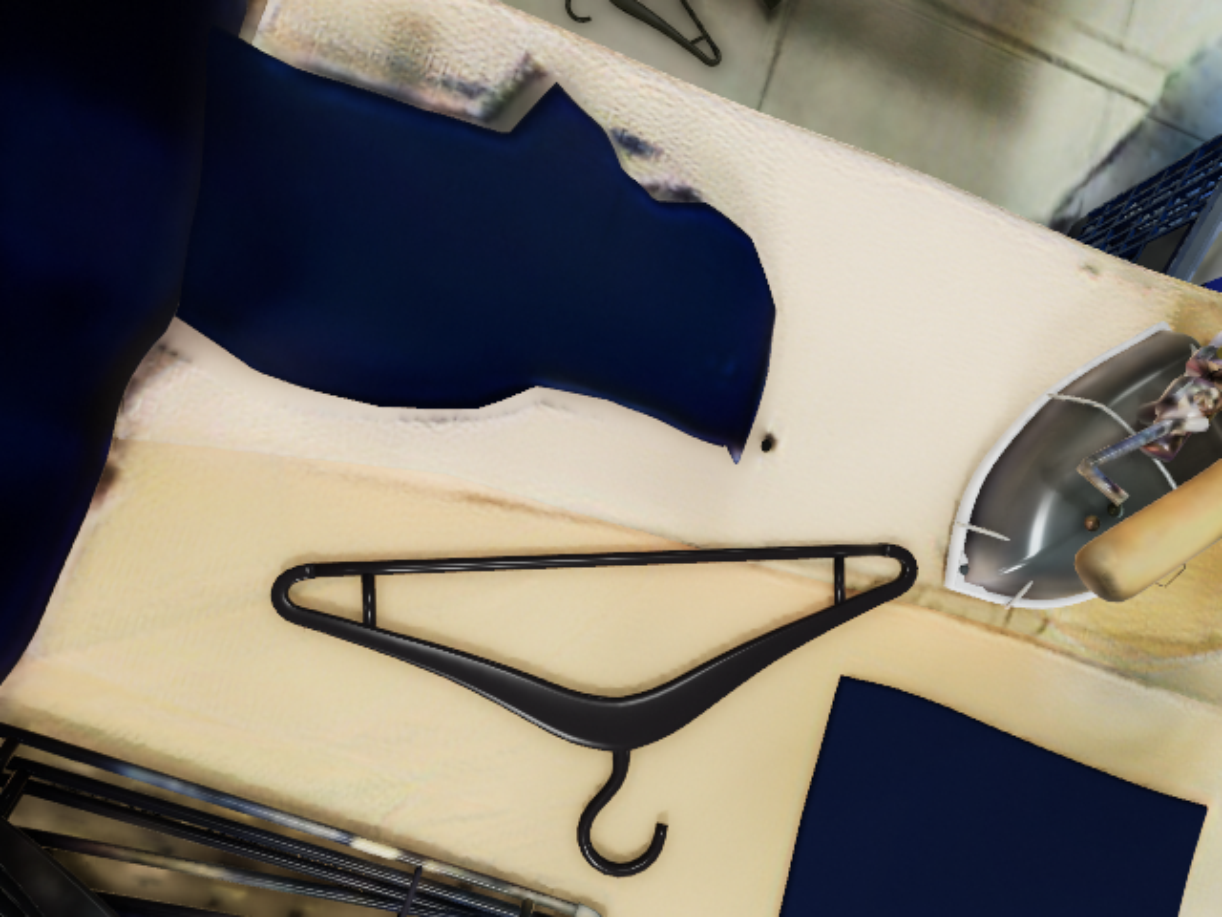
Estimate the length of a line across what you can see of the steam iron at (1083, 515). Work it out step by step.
Physical span ≈ 14.8 cm
Opposite edges: (1083, 365), (1083, 601)
Apparent span = 601 - 365 = 236 px
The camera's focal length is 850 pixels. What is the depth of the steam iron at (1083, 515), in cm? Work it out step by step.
Depth = focal length × physical span / apparent span = 850 × 14.8 / 236 = 53.3 cm
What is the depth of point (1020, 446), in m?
0.514
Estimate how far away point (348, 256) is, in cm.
46.5
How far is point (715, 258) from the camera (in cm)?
47.4
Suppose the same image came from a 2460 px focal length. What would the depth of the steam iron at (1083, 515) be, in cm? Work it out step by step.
Depth = focal length × physical span / apparent span = 2460 × 14.8 / 236 = 154.3 cm
